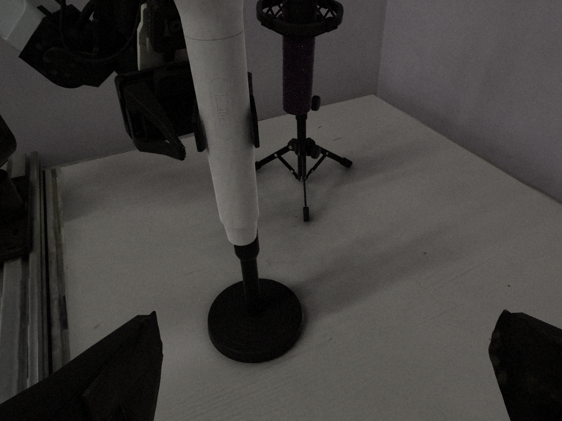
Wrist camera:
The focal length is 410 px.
Is it a move to the right to line the TCP up with the white microphone at (219, 112)? True or false? False.
How big a vertical shift, in the end effector's frame, aims the gripper at the purple glitter microphone at (300, 45)? Report lengths in cm. Roughly is fine. Write numbers in words. Three centimetres up.
Verify: TCP axis passes within 4 centimetres of the black tripod stand at (297, 12). True or false? False.
Can you confirm point (268, 366) lies to the right of the end effector? True or false? False.
depth from camera for the white microphone at (219, 112)
Report lengths in cm. Roughly is fine. Write numbers in words. Twenty-five centimetres.
remaining gripper advance to the black tripod stand at (297, 12)? Report lengths in cm. Roughly is fine. Write numbers in words. Forty centimetres.
lateral/vertical alignment correction for point (188, 71)
Report lengths in cm. Roughly is fine. Write numbers in words. Ten centimetres to the left; one centimetre up.
